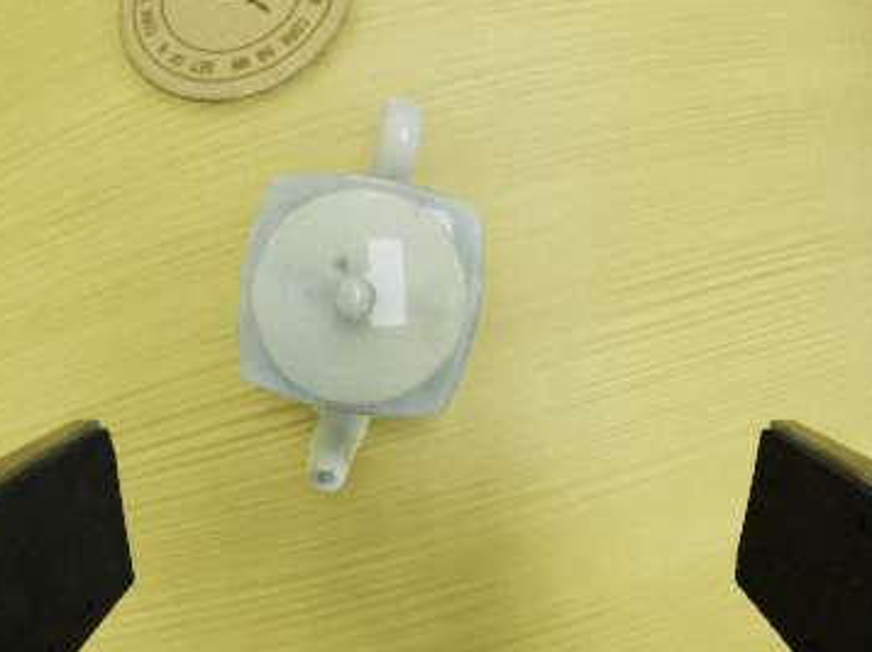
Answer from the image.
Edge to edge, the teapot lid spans 55 millimetres.
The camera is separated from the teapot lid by 150 millimetres.
